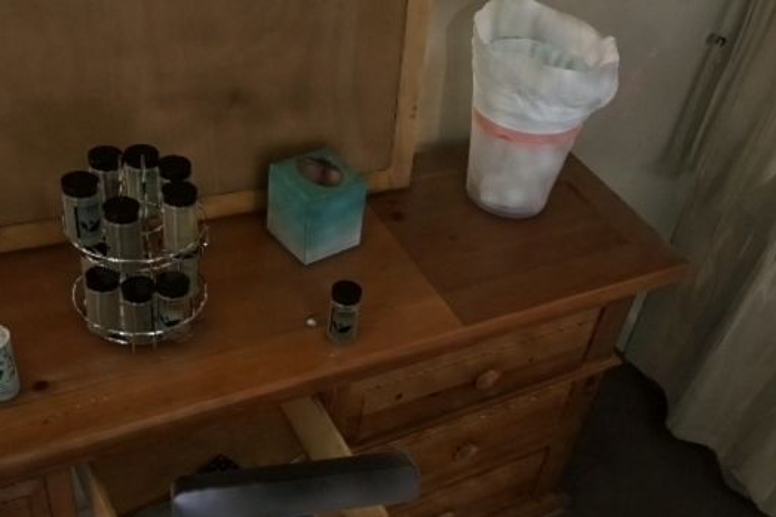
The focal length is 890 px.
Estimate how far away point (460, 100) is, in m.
1.79
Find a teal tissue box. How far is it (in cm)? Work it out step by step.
Location: (312, 192)
Edges: (314, 262), (319, 150)
Size in the image = √((319 - 314)² + (262 - 150)²) = 112 px
Real size ≈ 18.6 cm
Distance from the camera = focal length × real size / size in the image = 890 × 18.6 / 112 = 147.8 cm
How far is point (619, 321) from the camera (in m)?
1.78
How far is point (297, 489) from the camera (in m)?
0.63
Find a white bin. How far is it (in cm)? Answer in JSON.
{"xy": [554, 89], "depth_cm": 144.6}
